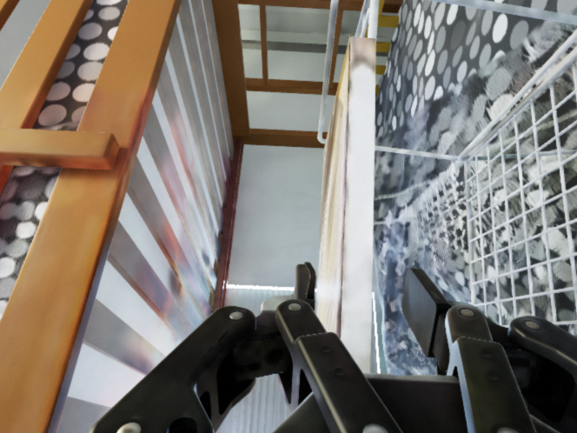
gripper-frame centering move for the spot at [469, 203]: Right: 19.7 centimeters, then down: 4.5 centimeters
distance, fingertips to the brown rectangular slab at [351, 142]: 6.7 centimeters
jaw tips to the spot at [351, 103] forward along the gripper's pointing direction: 4.4 centimeters
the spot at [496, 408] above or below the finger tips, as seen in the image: Below
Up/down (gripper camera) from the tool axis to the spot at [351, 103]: Up
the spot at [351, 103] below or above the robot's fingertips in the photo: Above
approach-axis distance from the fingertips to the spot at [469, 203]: 31.9 centimeters
